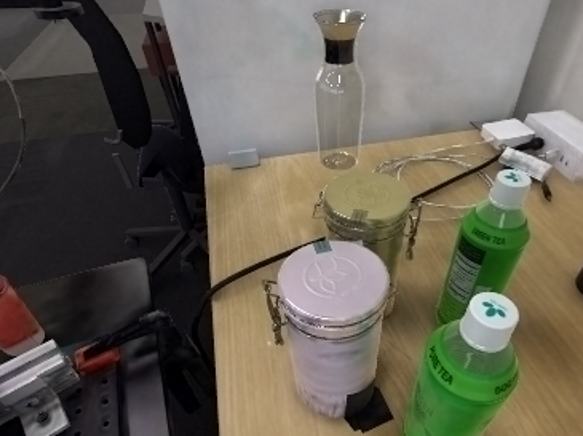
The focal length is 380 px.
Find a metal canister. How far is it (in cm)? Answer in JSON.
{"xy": [360, 211], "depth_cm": 37.0}
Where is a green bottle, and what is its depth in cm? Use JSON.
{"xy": [451, 420], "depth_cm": 28.1}
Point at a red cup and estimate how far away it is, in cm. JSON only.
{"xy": [10, 334], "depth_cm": 42.1}
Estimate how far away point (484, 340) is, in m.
0.23
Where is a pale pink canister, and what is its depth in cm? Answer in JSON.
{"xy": [333, 379], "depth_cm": 34.2}
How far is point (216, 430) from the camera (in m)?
1.15
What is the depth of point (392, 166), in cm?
75.3
